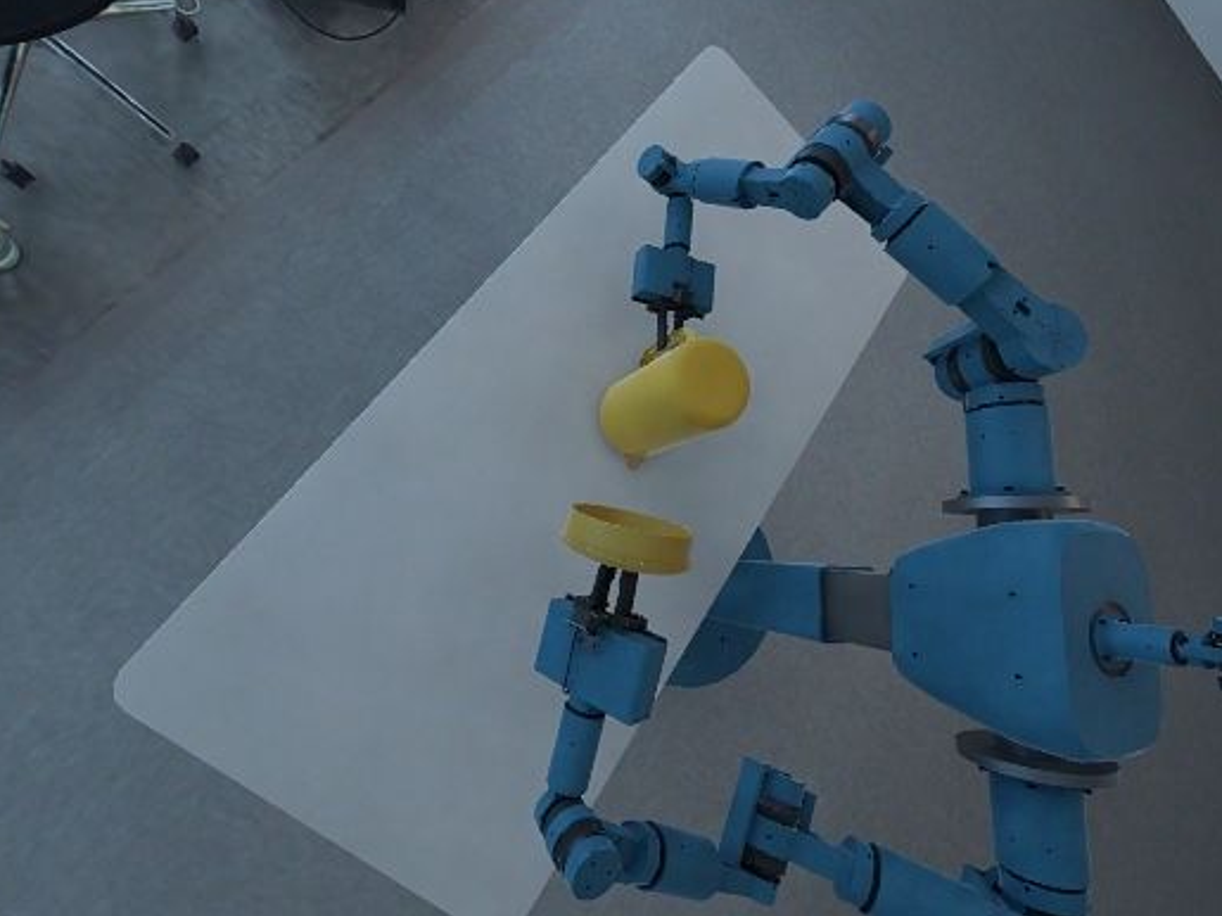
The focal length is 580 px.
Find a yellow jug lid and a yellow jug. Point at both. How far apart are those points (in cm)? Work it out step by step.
Yellow jug lid: pixel (653, 539), depth ≈ 57.1 cm
Yellow jug: pixel (710, 402), depth ≈ 82.3 cm
Difference across the image ≈ 19.7 cm
Depth difference = 82.3 - 57.1 = 25.2 cm
Total distance = √(difference across the image² + depth difference²) = √(19.7² + 25.2²) = 32.0 cm
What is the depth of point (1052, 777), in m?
0.701
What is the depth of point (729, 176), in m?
0.860
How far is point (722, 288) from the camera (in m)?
1.195
